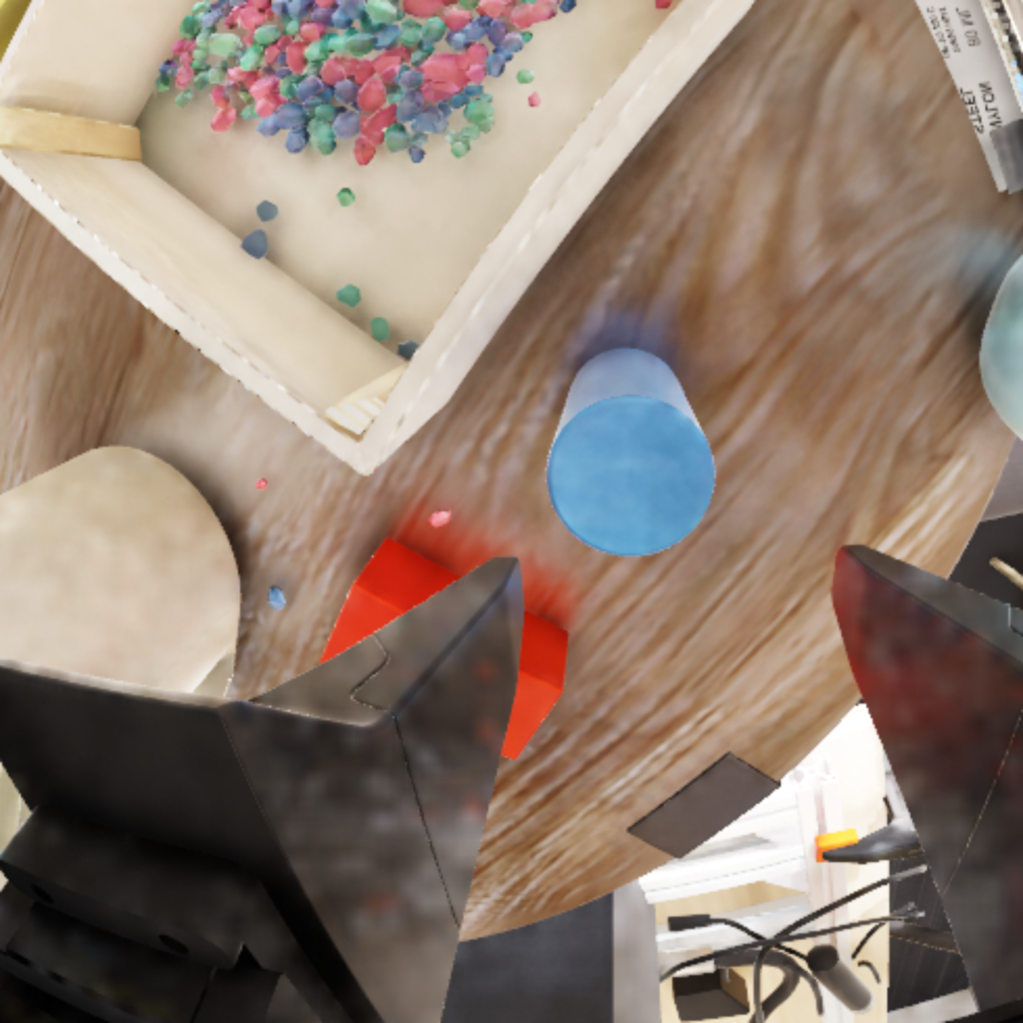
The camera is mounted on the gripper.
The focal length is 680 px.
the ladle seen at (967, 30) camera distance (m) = 0.144
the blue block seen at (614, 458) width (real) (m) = 0.028
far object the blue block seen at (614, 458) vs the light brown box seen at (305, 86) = light brown box
